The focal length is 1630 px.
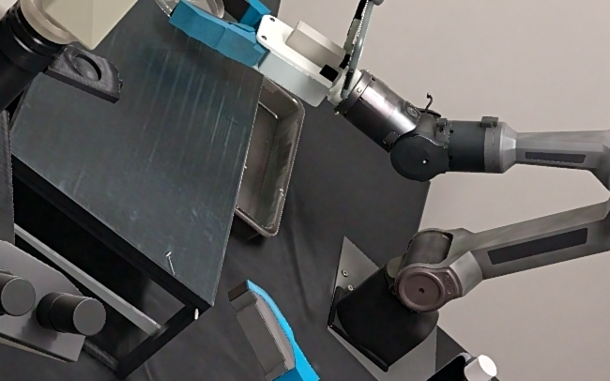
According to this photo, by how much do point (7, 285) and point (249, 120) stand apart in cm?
75.6

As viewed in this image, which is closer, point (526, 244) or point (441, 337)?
point (526, 244)

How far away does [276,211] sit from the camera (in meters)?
1.907

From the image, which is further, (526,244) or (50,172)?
(526,244)

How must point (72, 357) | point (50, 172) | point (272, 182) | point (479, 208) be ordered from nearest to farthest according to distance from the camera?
point (72, 357), point (50, 172), point (272, 182), point (479, 208)

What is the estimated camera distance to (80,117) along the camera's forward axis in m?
1.541

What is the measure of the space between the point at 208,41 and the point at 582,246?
1.530 feet

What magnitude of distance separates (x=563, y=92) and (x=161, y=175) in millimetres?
802

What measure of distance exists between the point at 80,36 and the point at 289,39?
1.934 feet

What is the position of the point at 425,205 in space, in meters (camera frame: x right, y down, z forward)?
(0.172, 0.021, 2.339)

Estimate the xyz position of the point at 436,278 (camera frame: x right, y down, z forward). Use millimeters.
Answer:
(147, 98, 1831)

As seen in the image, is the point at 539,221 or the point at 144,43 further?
the point at 539,221

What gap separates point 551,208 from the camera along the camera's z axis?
231.6 cm

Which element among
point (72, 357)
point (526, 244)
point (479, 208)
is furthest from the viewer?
point (479, 208)

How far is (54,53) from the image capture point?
1.214 m

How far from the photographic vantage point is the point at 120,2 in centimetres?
117.3

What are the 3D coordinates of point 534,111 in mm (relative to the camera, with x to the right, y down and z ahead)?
(311, -108, 2231)

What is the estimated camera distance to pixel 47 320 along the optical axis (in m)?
1.088

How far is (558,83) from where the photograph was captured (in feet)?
7.224

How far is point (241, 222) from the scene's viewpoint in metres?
1.873

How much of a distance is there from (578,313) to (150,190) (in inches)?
40.70

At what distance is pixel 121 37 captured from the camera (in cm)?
167.7

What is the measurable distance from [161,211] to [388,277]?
411mm
